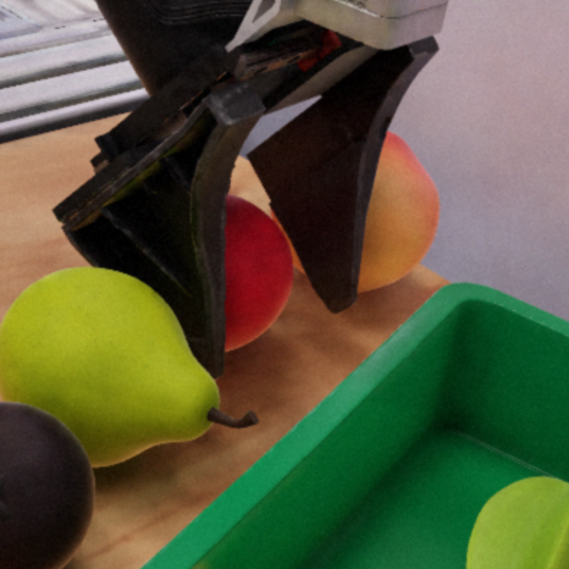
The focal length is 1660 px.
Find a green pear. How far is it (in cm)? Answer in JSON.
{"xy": [107, 337], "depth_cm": 56.7}
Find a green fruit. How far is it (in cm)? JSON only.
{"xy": [546, 552], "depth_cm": 53.8}
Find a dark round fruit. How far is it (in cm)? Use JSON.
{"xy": [13, 457], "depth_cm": 51.2}
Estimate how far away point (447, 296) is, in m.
0.640
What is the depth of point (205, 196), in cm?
58.3
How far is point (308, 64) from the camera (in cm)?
62.1
